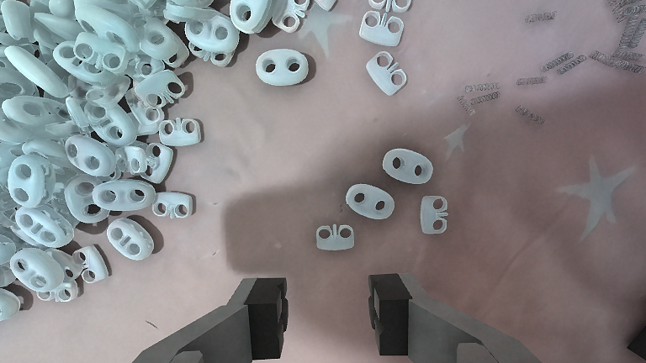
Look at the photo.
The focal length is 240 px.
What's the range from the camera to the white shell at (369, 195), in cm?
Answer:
10.4 cm
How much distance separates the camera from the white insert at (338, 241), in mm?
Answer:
112 mm
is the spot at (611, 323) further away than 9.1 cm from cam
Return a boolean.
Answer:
true
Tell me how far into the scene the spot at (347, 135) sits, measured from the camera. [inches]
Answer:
4.3 in
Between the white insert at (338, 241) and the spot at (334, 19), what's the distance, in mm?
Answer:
99 mm
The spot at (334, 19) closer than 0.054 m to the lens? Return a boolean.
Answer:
false
